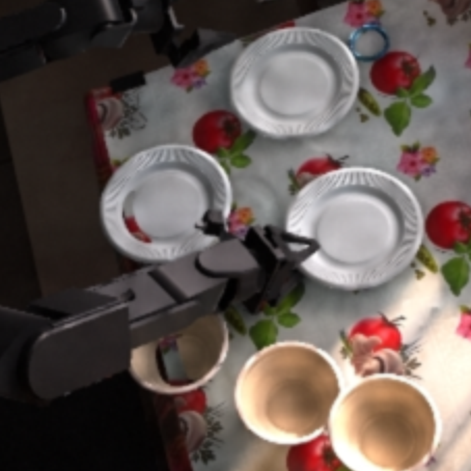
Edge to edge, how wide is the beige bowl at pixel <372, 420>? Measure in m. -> 0.14 metres.
